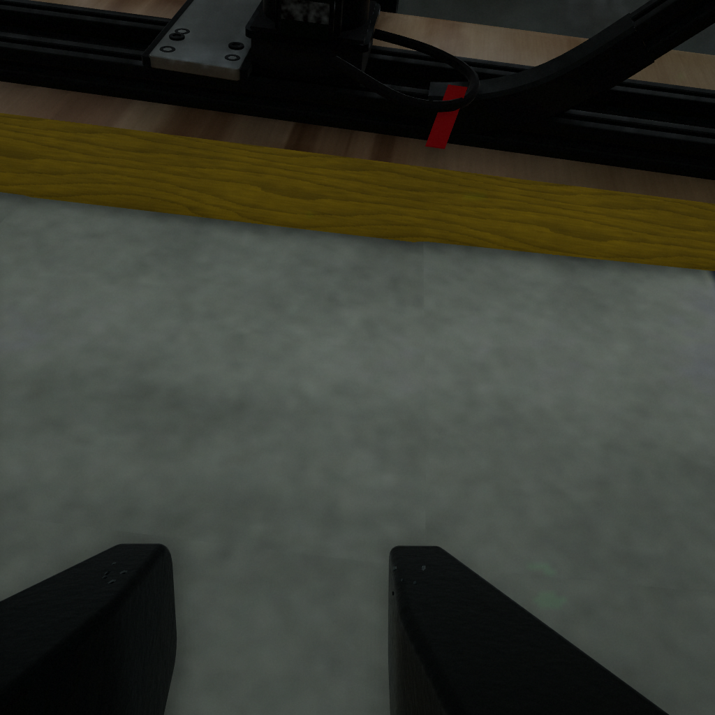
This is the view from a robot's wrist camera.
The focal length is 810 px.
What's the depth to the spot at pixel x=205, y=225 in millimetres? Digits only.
153
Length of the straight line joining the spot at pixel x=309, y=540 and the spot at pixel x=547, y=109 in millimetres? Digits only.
359
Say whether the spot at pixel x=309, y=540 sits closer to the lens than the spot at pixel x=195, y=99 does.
yes
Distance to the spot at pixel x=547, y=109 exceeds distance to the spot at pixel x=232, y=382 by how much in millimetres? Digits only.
290
